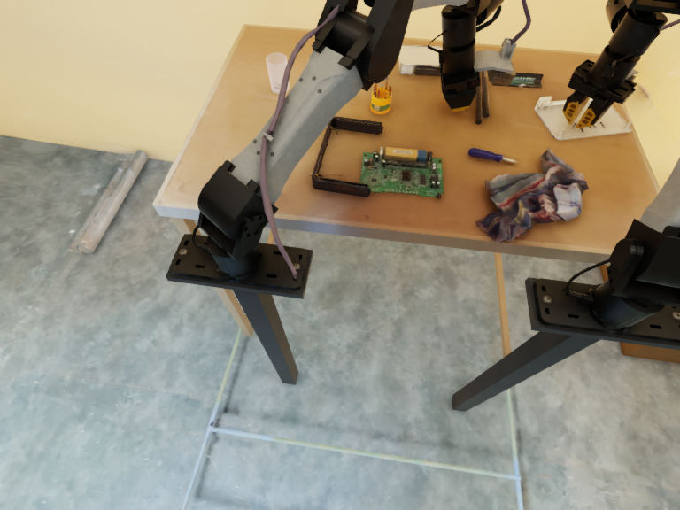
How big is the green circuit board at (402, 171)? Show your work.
True size ≈ 14.9 cm
Opposite edges: (361, 167), (442, 175)
Size in pixels = √((442 − 361)² + (175 − 167)²) = 81 px
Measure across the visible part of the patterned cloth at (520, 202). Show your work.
True size ≈ 19.6 cm
Opposite edges: (477, 225), (580, 173)
Size in pixels = √((580 − 477)² + (225 − 173)²) = 115 px
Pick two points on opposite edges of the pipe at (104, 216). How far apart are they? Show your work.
True size ≈ 50.8 cm
Opposite edges: (83, 252), (144, 151)
Size in pixels = √((144 − 83)² + (252 − 151)²) = 118 px
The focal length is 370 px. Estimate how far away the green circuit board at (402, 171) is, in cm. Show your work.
Depth = focal length × true size / size in pixels = 370 × 14.9 / 81 = 68.1 cm
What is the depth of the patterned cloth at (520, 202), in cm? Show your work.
Depth = focal length × true size / size in pixels = 370 × 19.6 / 115 = 63.1 cm
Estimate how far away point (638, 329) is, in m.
0.505
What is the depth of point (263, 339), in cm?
81.3
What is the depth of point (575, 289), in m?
0.536
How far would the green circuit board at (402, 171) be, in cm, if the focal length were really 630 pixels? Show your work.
Depth = focal length × true size / size in pixels = 630 × 14.9 / 81 = 115.9 cm
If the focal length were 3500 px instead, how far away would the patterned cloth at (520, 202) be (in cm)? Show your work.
Depth = focal length × true size / size in pixels = 3500 × 19.6 / 115 = 596.5 cm
